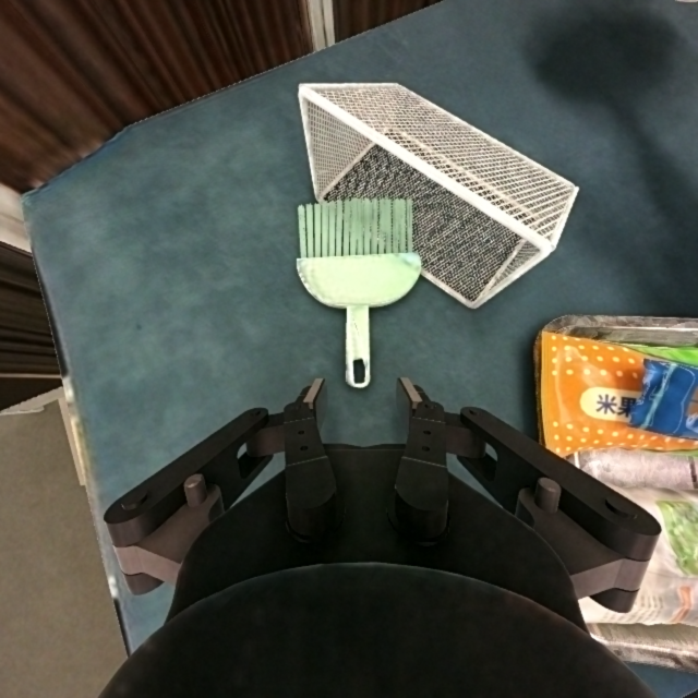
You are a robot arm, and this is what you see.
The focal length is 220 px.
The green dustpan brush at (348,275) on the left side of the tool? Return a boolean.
True
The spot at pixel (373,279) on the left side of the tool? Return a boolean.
False
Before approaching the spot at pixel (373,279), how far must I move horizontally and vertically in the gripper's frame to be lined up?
Aligning the claw with the spot at pixel (373,279) in the gripper's own frame takes 0.4 in to the right and 3.1 in up.
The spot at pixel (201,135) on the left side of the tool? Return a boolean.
True
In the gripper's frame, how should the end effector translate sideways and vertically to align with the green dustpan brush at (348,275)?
You'd move 0.5 in to the left and 3.3 in up.
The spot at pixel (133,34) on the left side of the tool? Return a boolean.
True
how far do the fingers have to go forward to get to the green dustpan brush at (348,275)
3.4 in ahead.
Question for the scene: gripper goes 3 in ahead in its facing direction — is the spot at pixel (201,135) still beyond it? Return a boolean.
True
